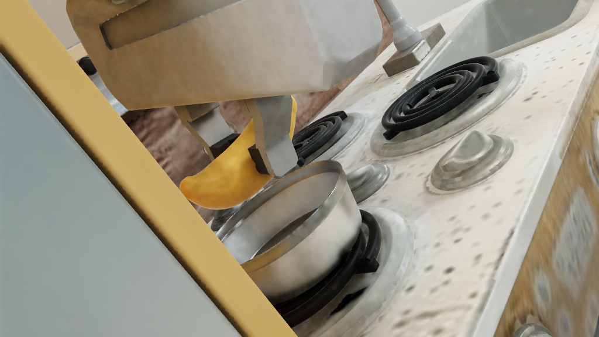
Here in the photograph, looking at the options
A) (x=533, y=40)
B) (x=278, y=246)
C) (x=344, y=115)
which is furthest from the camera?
(x=344, y=115)

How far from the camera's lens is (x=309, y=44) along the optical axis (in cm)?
16.8

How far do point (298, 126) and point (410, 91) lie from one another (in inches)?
8.80

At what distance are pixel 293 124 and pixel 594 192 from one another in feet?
0.618

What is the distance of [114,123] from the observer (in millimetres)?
108

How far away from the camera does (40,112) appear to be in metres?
0.099

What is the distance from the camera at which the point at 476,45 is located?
0.582 metres

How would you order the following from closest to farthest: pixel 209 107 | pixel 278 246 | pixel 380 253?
pixel 278 246 < pixel 380 253 < pixel 209 107

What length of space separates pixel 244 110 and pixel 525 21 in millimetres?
508

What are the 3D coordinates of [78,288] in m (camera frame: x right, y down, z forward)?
(-0.045, 0.024, 0.098)

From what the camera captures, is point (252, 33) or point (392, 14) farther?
point (392, 14)

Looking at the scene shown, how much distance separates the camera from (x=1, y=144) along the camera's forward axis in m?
0.094

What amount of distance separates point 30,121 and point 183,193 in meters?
0.136

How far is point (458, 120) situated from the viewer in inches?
13.10

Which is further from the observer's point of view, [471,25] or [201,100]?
[471,25]

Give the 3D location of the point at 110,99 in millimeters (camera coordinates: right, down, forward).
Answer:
(-181, -66, 462)

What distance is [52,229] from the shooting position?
0.097 m

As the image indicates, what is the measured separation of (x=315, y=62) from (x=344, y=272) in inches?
4.37

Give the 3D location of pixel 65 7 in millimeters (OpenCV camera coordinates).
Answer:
(-289, -198, 595)

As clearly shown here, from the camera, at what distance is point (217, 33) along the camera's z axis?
20.1cm

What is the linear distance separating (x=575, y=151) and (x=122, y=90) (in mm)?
276

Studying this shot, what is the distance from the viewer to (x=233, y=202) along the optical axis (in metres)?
0.248

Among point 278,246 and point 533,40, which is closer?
point 278,246
